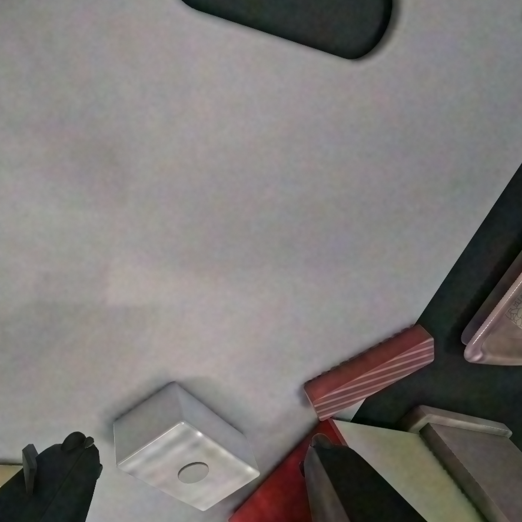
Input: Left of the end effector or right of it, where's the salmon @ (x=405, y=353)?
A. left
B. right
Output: B.
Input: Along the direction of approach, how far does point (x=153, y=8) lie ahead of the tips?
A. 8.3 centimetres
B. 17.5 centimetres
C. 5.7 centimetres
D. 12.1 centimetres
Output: C.
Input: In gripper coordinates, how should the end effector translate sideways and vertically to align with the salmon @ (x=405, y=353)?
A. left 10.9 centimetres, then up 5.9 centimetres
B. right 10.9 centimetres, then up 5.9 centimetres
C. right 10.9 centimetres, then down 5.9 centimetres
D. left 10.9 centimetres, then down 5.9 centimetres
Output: C.
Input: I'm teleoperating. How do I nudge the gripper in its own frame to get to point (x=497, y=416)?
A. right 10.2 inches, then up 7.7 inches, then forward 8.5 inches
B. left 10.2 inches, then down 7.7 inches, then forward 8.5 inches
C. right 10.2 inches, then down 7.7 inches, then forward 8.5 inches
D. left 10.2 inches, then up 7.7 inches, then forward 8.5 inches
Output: C.
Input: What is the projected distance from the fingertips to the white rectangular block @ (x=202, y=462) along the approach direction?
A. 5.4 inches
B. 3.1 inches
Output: B.
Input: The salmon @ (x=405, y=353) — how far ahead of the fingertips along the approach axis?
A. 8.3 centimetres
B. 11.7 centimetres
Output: B.
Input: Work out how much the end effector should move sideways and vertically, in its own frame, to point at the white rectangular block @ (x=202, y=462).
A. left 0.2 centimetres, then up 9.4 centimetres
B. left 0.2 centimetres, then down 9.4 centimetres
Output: B.
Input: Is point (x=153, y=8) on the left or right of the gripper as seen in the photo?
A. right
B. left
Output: B.
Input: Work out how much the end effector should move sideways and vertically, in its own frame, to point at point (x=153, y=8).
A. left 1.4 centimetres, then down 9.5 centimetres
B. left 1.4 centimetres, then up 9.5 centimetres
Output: B.
